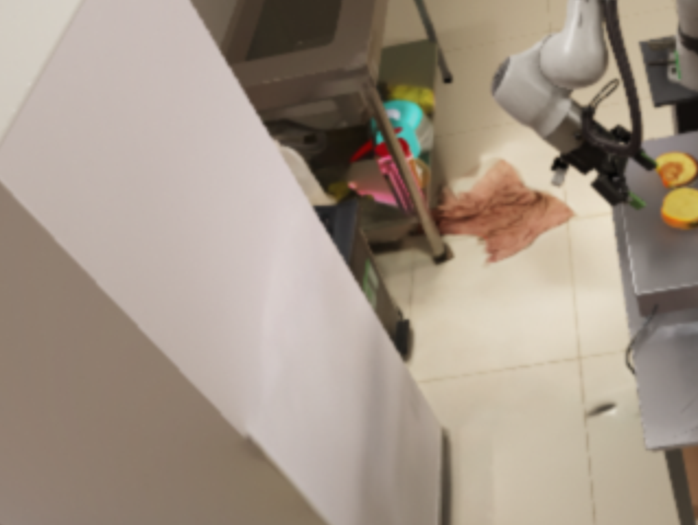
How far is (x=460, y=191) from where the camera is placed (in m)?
3.237

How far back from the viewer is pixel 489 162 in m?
3.281

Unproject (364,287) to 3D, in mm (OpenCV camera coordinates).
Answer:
(55, 74, 2604)

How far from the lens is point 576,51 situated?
1.269m

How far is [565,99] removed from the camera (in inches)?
54.52

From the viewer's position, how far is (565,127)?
54.36 inches

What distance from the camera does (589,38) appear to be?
1269mm

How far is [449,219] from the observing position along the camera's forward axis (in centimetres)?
316.3

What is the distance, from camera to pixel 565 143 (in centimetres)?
139.7

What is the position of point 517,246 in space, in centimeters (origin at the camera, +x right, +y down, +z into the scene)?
(59.3, -5.1, 297.5)

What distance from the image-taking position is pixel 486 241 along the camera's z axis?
3037mm
